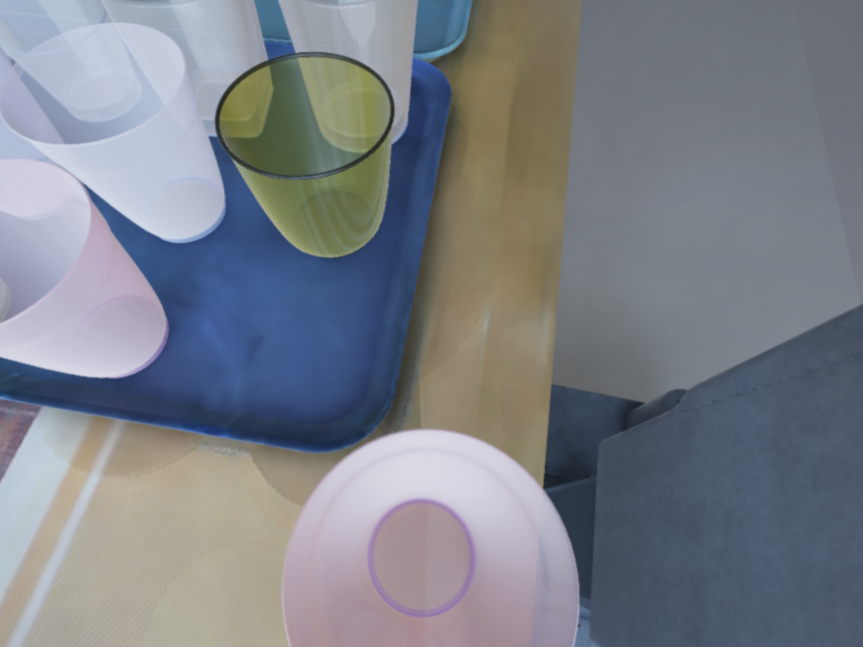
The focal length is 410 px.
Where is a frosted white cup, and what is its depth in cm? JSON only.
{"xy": [112, 84], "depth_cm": 19.8}
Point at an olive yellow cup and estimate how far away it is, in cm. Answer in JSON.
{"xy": [315, 188], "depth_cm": 16.2}
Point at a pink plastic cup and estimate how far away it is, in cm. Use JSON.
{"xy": [393, 601], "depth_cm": 16.4}
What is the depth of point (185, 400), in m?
0.196
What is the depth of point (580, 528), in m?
0.411
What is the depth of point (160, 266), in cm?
22.4
